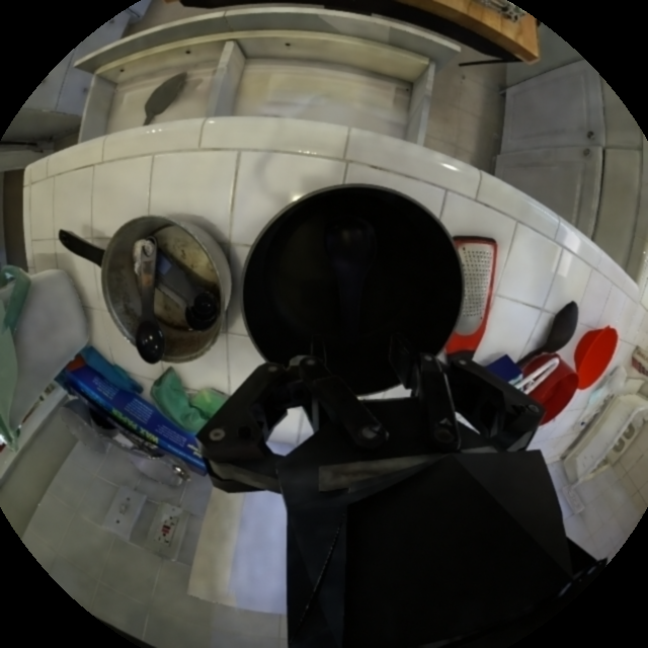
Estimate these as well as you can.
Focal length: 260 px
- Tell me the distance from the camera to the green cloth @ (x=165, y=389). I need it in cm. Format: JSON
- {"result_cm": 31.6}
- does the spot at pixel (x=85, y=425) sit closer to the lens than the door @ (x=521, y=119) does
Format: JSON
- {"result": true}
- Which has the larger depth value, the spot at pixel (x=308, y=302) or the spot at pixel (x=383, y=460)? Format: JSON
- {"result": "spot at pixel (x=308, y=302)"}
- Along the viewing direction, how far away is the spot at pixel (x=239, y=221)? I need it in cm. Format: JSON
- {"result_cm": 24.6}
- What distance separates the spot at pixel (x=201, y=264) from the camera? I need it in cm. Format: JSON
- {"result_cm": 26.3}
